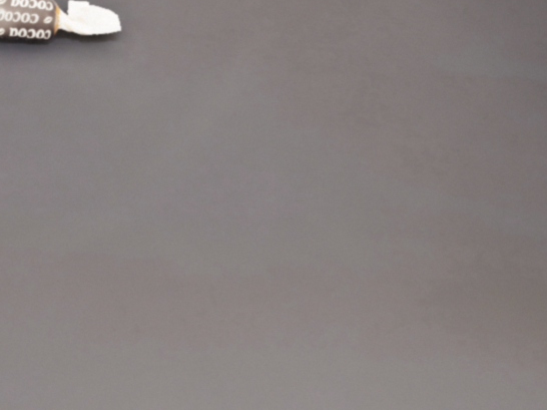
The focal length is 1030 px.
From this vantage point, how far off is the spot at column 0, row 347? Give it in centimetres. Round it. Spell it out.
Twenty-four centimetres.
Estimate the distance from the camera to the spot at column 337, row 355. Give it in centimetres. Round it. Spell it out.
Twenty-six centimetres.
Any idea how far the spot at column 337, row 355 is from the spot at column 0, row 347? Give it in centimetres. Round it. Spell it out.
Eight centimetres.
